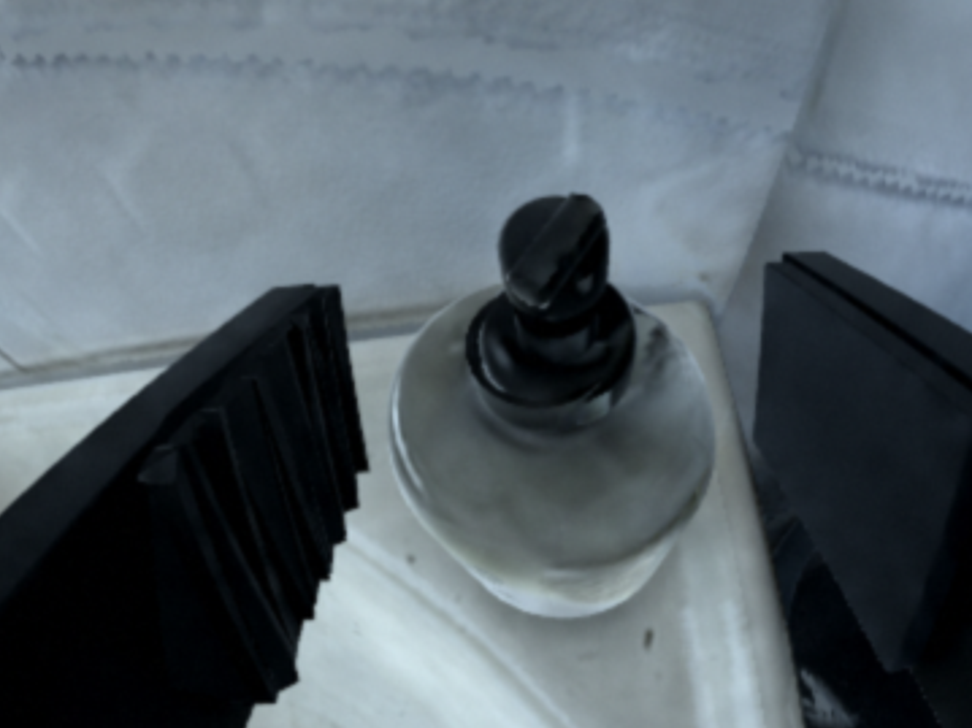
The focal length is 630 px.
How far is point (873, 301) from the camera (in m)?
0.059
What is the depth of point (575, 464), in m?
0.111
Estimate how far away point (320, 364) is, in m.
0.073
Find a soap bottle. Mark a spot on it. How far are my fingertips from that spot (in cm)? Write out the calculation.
Where the fingertips would meet: at (556, 370), depth ≈ 8.4 cm
Soap bottle: at (499, 515), depth ≈ 11.3 cm
Forward = object depth - fingertip depth = 11.3 - 8.4 = 2.9 cm
Right of the fingertips ≈ -0.9 cm
Down from the fingertips ≈ 2.8 cm
Distance = √(forward² + right² + down²) = √(2.9² + (-0.9)² + 2.8²) = 4.1 cm
